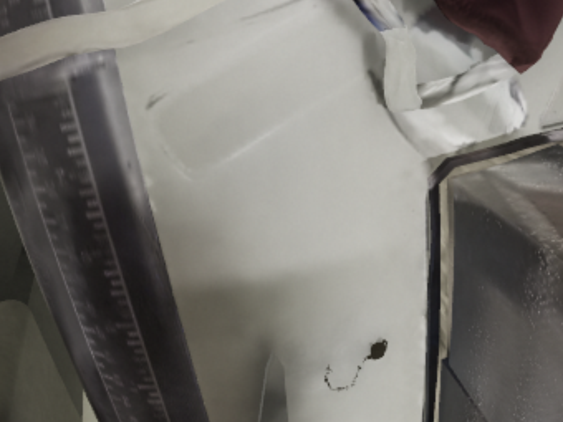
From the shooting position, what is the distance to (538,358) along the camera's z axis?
0.385 ft

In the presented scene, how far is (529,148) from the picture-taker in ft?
0.57

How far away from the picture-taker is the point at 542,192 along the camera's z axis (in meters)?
0.13

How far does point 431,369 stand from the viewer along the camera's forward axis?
0.649ft

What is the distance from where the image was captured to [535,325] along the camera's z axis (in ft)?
0.39

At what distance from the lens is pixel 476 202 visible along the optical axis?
0.448ft

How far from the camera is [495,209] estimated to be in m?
0.13
